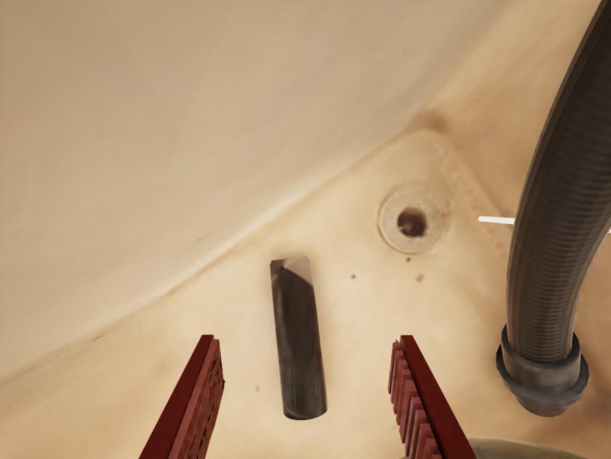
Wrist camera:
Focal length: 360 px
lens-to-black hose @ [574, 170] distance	12.4cm
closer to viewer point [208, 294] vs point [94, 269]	point [94, 269]
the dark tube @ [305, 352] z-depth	25.4cm
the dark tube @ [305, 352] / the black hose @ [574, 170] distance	19.3cm
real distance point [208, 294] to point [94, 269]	16.2cm
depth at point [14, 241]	7.5cm
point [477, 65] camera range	18.7cm
